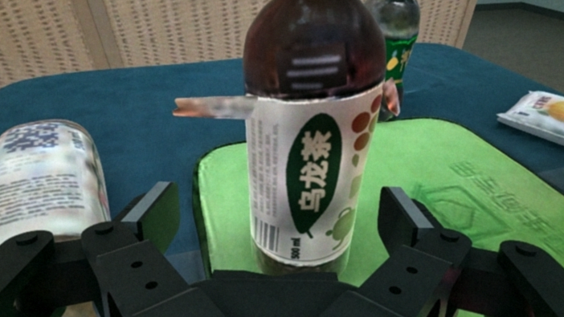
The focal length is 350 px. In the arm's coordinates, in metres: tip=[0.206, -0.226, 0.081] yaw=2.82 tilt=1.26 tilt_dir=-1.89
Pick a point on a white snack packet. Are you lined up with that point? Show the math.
White snack packet: at (562, 123)
Going straight down, the gripper lands at: (276, 309)
Offset right in the image ≈ 0.281 m
Offset up in the image ≈ 0.193 m
Image right, in the arm's axes = (cos(yaw), sin(yaw)) = (cos(2.82), sin(2.82)) = (-0.949, 0.316)
Image up, in the arm's axes = (-sin(yaw), cos(yaw)) = (-0.316, -0.949)
Move = offset right × image right + offset up × image up = 0.281 × (-0.949, 0.316) + 0.193 × (-0.316, -0.949) = (-0.328, -0.094) m
Target = tip + move = (0.206, -0.226) + (-0.328, -0.094) = (-0.122, -0.320) m
Distance to move = √((-0.328)² + (-0.094)²) = 0.341 m
Lined up (within 0.02 m)? 0.341 ≥ 0.02, so no
